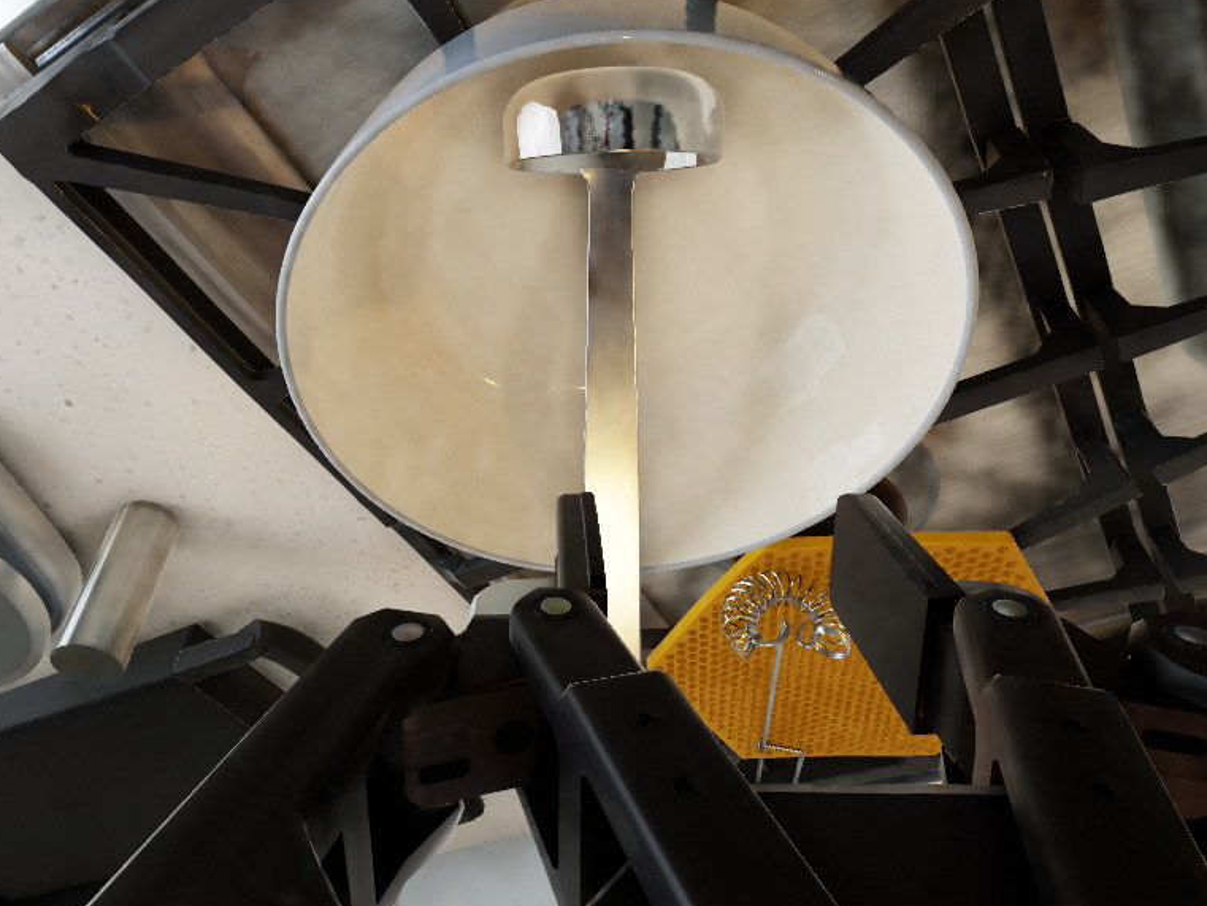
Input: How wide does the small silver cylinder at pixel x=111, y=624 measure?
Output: 1.2 in
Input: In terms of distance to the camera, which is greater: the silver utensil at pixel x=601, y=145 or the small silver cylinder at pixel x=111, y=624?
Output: the small silver cylinder
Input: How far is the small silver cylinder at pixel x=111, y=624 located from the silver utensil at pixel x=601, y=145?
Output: 12.5 in
